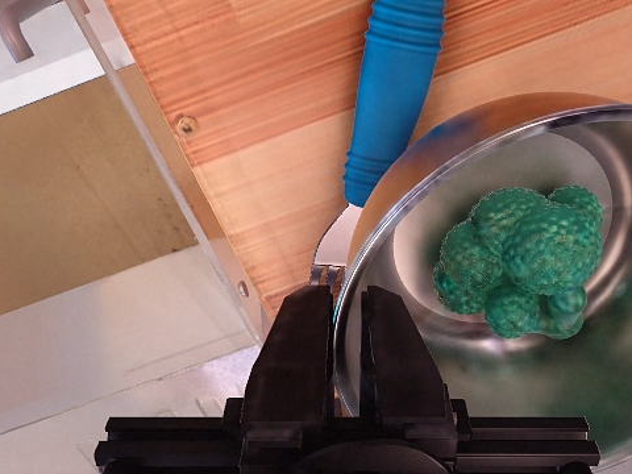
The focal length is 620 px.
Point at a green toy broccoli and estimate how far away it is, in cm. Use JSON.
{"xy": [544, 250], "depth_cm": 16.5}
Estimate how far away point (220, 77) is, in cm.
20.4
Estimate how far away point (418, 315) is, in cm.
21.1
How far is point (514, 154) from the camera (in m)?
0.184
